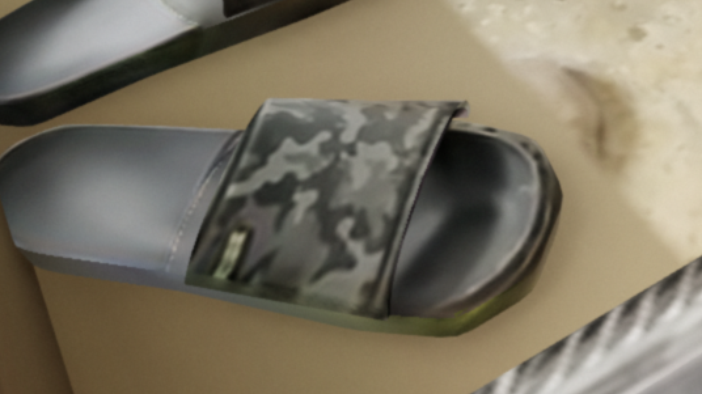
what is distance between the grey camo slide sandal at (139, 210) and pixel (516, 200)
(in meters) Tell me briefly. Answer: Roughly 0.186 metres.
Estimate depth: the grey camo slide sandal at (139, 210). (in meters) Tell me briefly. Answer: 0.434 metres.
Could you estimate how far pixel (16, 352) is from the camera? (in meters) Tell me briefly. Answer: Roughly 0.354 metres from the viewpoint.
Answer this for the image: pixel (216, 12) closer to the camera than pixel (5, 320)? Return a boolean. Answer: False
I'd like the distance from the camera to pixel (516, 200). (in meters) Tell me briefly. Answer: I'd estimate 0.406 metres.
